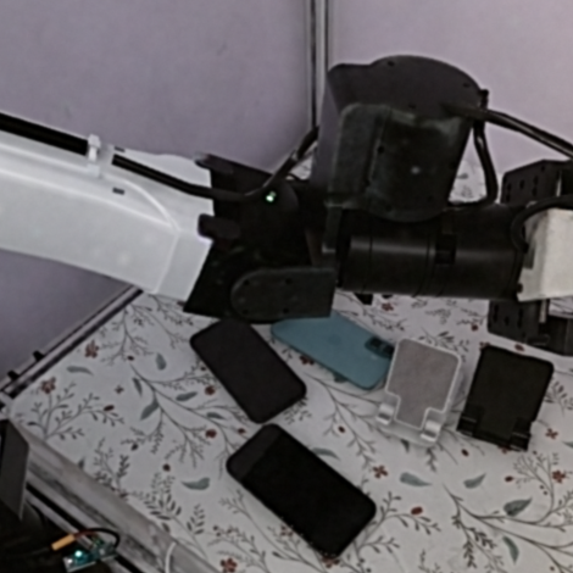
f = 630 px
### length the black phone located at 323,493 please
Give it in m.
0.148 m

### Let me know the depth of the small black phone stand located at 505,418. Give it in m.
0.634 m

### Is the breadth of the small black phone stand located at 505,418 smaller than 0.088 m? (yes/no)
yes

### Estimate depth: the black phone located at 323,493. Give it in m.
0.611 m

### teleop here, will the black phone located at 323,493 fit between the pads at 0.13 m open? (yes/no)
yes

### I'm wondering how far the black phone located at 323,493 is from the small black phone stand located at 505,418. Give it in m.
0.197 m

